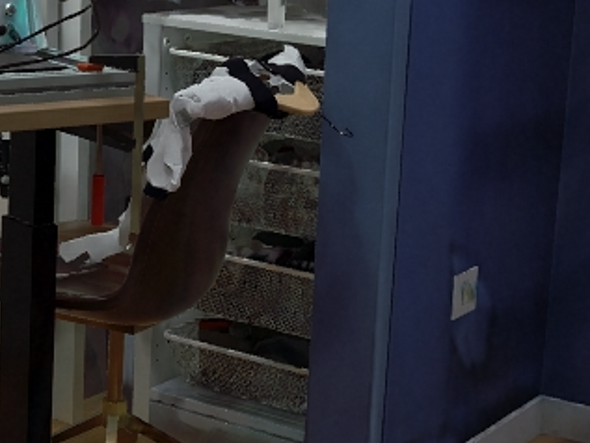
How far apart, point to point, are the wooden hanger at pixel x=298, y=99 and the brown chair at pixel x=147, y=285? 0.40 meters
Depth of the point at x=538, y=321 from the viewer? 3.34 meters
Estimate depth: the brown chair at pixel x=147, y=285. 2.62 meters
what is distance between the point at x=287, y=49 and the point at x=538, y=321 0.92 meters
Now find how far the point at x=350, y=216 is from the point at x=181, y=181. 0.31 meters
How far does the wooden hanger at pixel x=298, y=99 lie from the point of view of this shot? 2.63 meters
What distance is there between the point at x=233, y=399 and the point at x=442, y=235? 0.62 meters
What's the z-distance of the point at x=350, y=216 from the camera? 2.70 meters
